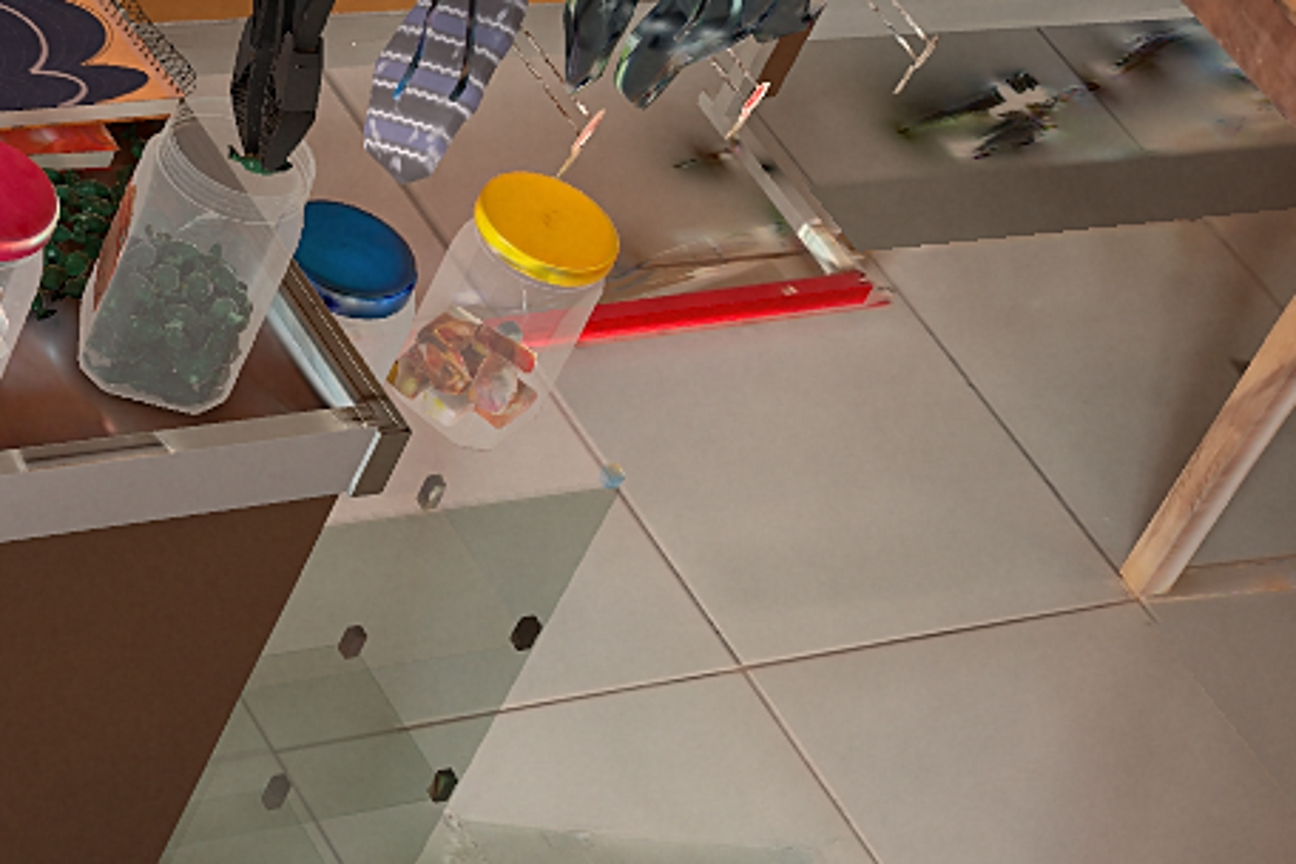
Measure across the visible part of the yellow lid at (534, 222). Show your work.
True size ~ 11.9 cm
Endpoints: (480, 196), (613, 262)
Size in pixels = sqrt((613 - 480)**2 + (262 - 196)**2) = 148 px
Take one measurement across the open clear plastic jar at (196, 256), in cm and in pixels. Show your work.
True size ~ 12.8 cm
Endpoints: (114, 220), (275, 292)
Size in pixels = sqrt((275 - 114)**2 + (292 - 220)**2) = 176 px
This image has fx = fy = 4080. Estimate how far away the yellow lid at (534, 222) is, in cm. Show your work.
Depth = focal length * true size / size in pixels = 4080 * 11.9 / 148 = 328.1 cm
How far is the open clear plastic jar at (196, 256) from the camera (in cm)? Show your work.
Depth = focal length * true size / size in pixels = 4080 * 12.8 / 176 = 296.7 cm
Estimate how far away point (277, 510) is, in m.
2.919
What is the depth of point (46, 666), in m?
2.914
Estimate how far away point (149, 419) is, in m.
2.843
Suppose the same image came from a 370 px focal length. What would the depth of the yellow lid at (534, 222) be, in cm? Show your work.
Depth = focal length * true size / size in pixels = 370 * 11.9 / 148 = 29.8 cm
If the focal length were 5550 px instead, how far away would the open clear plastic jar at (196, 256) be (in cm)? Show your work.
Depth = focal length * true size / size in pixels = 5550 * 12.8 / 176 = 403.6 cm
